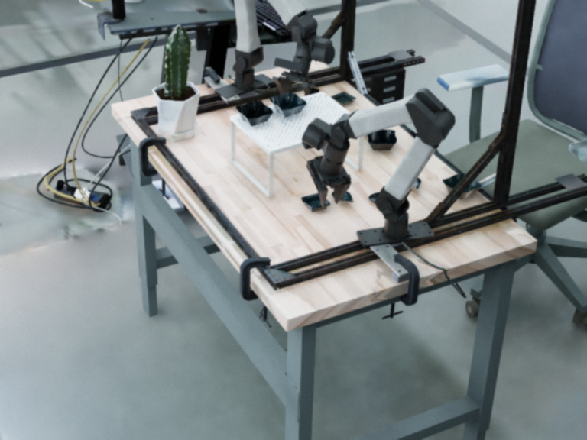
> distance from camera to the hexagonal container at x=192, y=136, in centimeters?
347
> Can you tell how far the white perforated shelf at x=235, y=118 is from the camera, in centimeters?
327
> Looking at this photo, is the spot at pixel x=541, y=271 or the white hexagonal plant pot at x=170, y=98 farther from where the picture was taken?
spot at pixel x=541, y=271
> Depth reading at the spot at pixel x=172, y=400, in centimeters?
373
> Report the depth value at the spot at pixel x=524, y=4. Measure in centimeters.
283
